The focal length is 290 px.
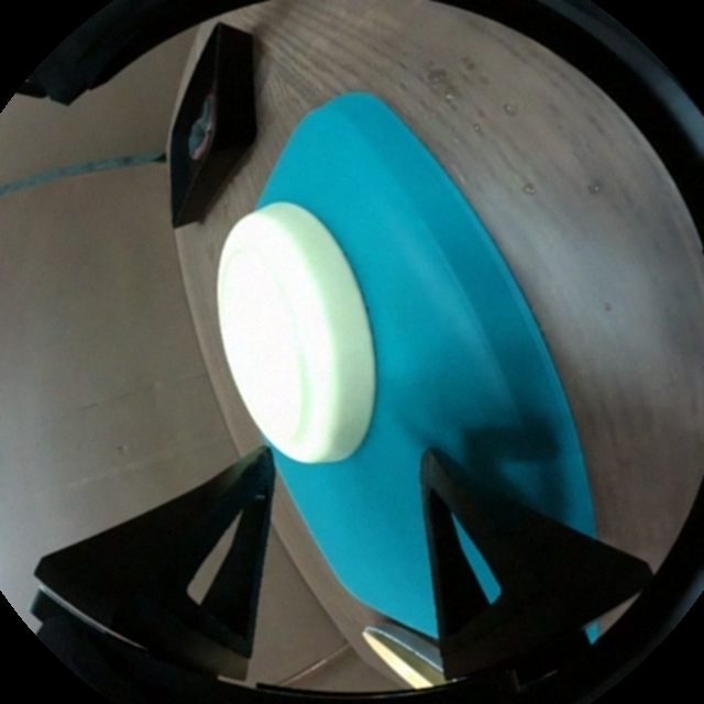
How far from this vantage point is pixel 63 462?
33.3 cm

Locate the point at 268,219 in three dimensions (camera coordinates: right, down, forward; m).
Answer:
(-0.044, -0.070, 0.140)

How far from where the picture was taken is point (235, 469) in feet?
0.23

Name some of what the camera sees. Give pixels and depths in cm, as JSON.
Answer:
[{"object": "dark tray", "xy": [233, 76], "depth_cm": 16.4}]

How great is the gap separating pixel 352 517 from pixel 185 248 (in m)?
0.57

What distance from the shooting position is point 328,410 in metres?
0.14

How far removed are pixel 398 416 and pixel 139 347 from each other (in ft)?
1.92

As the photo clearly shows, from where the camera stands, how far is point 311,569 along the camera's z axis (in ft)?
1.42

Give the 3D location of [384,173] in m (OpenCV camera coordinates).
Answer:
(0.013, -0.071, 0.101)

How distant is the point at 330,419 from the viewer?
13.8cm

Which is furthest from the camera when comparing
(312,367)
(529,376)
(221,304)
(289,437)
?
(221,304)

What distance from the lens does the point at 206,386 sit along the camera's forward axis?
55.5 cm

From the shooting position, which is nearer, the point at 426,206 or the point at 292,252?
the point at 426,206

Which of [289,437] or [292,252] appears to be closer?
[292,252]

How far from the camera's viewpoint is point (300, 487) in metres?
0.26

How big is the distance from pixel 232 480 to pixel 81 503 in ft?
1.99

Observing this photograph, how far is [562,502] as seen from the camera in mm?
82

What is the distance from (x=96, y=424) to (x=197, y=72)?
60.3 cm
